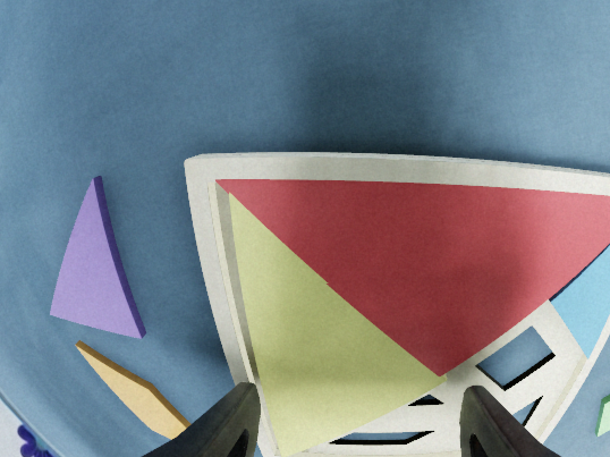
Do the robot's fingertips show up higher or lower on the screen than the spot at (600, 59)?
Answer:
Lower.
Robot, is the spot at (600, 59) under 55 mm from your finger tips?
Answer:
No.
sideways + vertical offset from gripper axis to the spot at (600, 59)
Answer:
Right 64 mm, up 103 mm.
